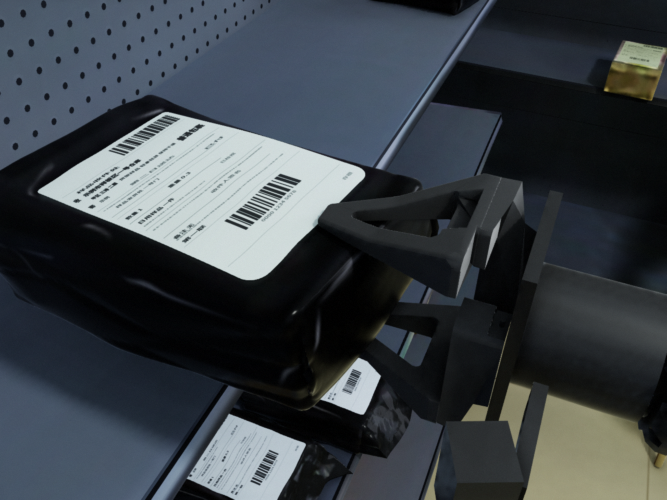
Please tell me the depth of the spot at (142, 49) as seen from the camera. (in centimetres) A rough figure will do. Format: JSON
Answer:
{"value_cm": 71}
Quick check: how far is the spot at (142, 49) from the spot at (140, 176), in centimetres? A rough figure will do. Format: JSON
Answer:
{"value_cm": 42}
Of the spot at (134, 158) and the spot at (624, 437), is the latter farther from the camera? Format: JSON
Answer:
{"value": true}
